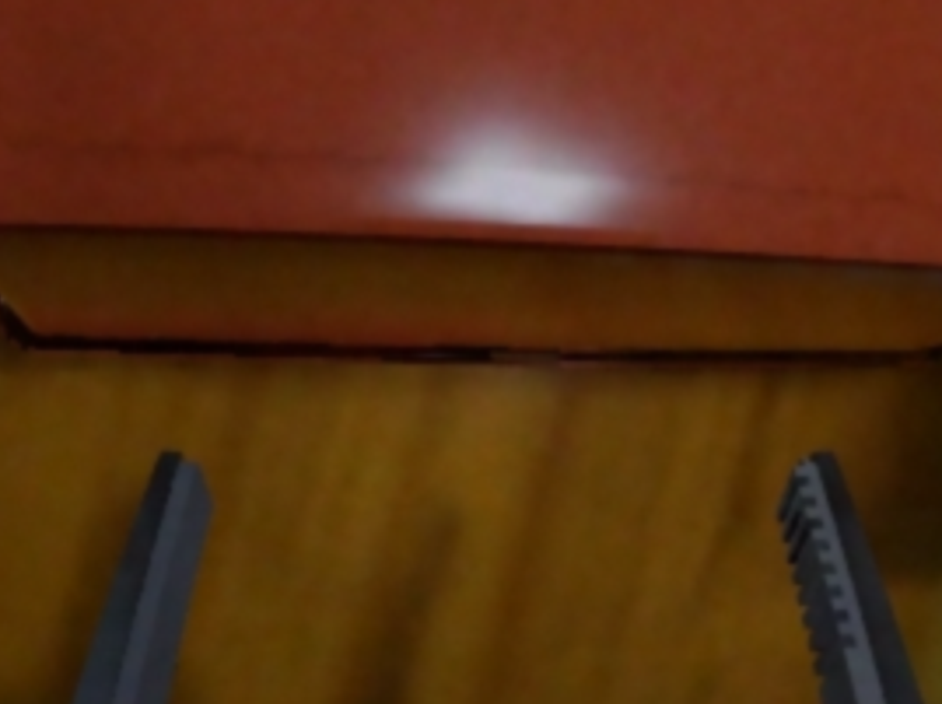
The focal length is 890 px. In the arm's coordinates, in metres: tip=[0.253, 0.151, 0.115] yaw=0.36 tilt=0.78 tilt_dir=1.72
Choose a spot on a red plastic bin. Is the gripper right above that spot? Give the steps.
Red plastic bin: pixel (663, 50)
Where the gripper would land: (404, 429)
Error right in the image ≈ 0.029 m
Error up in the image ≈ 0.071 m
Image right, in the arm's axes = (cos(yaw), sin(yaw)) = (cos(0.36), sin(0.36)) = (0.936, 0.352)
Image up, in the arm's axes = (-sin(yaw), cos(yaw)) = (-0.352, 0.936)
Move = error right × image right + error up × image up = 0.029 × (0.936, 0.352) + 0.071 × (-0.352, 0.936) = (0.002, 0.077) m
Target = tip + move = (0.253, 0.151) + (0.002, 0.077) = (0.255, 0.228) m
Length of the move = √(0.002² + 0.077²) = 0.077 m
Lined up (within 0.02 m)? 0.077 ≥ 0.02, so no
